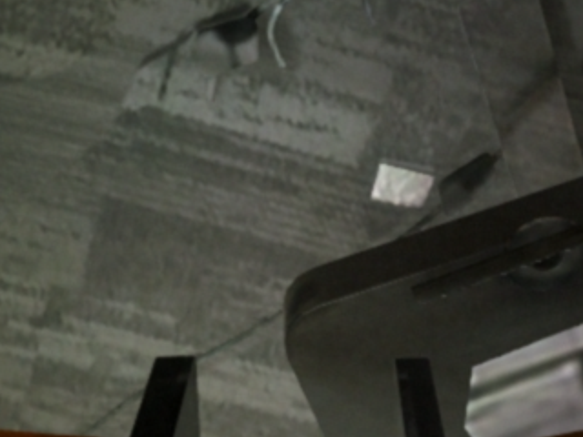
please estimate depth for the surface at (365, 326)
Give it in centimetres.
28.8

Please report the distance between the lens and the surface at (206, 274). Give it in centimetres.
116.5

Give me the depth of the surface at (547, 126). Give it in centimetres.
95.9

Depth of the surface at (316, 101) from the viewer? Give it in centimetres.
105.9

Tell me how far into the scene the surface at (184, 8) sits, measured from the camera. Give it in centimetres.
101.3

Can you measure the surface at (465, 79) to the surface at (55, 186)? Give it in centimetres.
44.7

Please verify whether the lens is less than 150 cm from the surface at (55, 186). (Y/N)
Y

